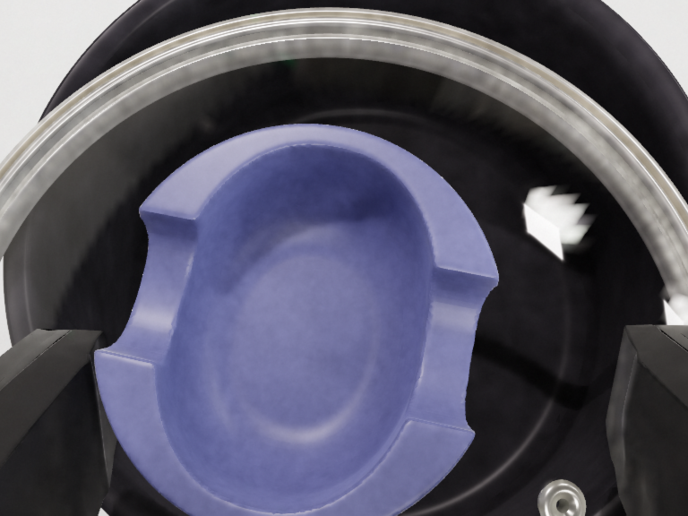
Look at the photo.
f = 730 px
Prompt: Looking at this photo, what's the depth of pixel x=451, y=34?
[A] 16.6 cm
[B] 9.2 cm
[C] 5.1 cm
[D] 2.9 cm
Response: [A]

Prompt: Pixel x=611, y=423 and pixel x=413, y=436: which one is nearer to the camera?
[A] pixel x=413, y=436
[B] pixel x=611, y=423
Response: [A]

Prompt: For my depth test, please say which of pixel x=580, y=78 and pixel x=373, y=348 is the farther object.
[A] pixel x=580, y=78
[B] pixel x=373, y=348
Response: [A]

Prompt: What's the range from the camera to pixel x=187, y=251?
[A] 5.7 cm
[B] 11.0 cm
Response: [B]

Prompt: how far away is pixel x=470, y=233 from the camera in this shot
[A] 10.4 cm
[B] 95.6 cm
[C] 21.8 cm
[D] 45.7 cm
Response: [A]

